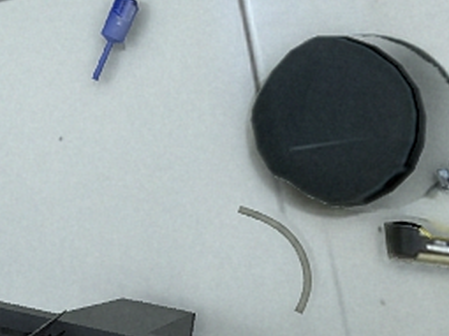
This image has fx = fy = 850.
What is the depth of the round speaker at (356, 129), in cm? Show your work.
Physical size ≈ 9.1 cm
Opposite edges: (267, 76), (415, 165)
Size in the image = sqrt((415 - 267)^2 + (165 - 76)^2) = 173 px
Distance = focal length * physical size / size in the image = 850 * 9.1 / 173 = 44.7 cm
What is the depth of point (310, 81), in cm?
46.8
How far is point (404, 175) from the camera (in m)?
0.456
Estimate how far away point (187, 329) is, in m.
0.472
